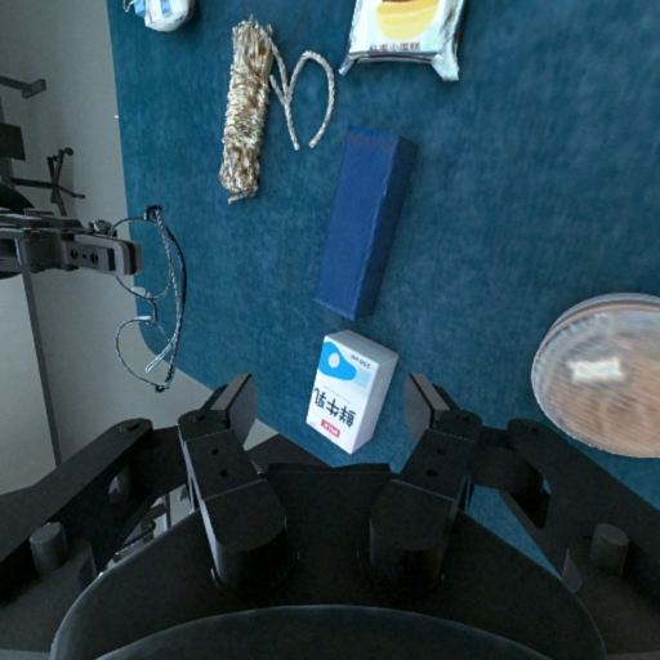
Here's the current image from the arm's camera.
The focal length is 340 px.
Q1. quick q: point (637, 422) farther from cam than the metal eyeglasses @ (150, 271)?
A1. No

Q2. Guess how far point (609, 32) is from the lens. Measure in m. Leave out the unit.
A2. 0.202

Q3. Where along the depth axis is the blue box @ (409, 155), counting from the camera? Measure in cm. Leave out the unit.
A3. 27.5

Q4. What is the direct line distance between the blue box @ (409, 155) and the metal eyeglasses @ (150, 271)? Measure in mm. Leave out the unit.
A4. 215

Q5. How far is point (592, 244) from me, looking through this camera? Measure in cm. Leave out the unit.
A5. 22.4

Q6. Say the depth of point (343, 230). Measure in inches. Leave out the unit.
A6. 11.9

